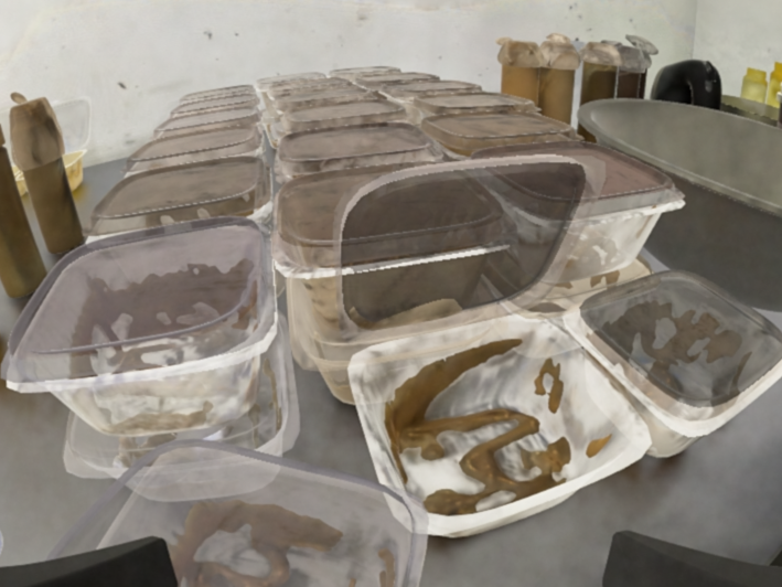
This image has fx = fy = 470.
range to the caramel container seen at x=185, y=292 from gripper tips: 14 cm
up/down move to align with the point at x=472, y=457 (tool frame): 6 cm down
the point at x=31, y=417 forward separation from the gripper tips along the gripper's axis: 17 cm
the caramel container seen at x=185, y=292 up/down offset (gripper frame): 4 cm up
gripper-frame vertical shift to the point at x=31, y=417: 6 cm down
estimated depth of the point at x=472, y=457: 23 cm
